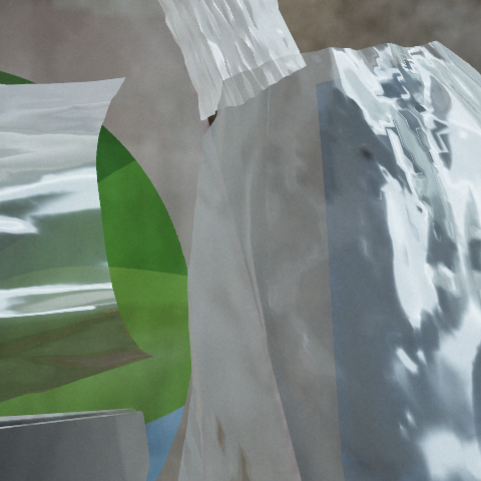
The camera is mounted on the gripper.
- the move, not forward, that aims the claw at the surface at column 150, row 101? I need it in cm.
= left by 4.3, then up by 2.9
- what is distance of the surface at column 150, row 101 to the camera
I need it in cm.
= 16.8
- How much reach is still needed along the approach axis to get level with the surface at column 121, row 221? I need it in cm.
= 5.8
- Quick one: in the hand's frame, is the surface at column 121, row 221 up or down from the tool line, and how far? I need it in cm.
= up by 0.7
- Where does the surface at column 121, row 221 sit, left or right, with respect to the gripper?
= left
